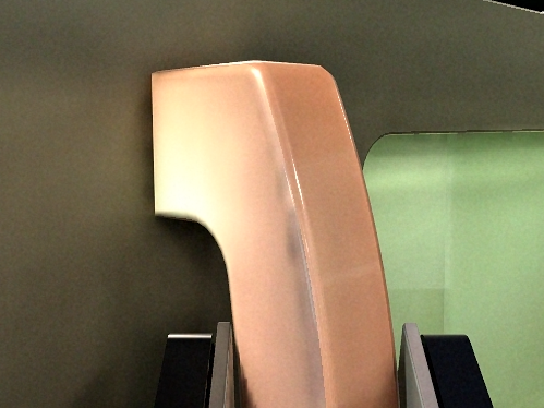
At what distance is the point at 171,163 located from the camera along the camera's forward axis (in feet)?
0.301

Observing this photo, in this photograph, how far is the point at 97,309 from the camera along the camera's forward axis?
0.092 metres

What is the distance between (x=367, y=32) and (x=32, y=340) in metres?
0.072

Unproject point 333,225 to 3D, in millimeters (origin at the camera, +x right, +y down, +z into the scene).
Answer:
(7, 2, 80)

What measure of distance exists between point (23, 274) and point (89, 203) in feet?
0.038

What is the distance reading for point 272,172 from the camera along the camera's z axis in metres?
0.079

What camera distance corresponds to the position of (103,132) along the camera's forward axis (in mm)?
91

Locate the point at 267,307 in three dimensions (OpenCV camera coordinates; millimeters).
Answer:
(0, 11, 81)

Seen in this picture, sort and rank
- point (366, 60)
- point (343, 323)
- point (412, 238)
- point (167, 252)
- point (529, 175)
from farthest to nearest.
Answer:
point (529, 175) → point (412, 238) → point (366, 60) → point (167, 252) → point (343, 323)

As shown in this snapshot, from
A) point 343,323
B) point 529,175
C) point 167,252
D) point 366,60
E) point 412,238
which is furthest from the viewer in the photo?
point 529,175

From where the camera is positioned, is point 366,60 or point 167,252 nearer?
point 167,252

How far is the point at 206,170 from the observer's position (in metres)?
0.087

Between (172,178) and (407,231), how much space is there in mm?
70

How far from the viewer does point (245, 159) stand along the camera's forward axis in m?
0.082

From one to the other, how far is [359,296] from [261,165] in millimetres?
18

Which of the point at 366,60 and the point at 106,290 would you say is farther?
the point at 366,60

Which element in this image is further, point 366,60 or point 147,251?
point 366,60

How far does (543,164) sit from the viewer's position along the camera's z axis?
186 millimetres

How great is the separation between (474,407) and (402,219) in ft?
0.245

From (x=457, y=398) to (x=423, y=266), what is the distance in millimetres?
78

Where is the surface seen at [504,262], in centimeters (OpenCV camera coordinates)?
(5.5, 1.4, 17.6)

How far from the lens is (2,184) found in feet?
0.271

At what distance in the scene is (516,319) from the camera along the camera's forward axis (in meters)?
0.182
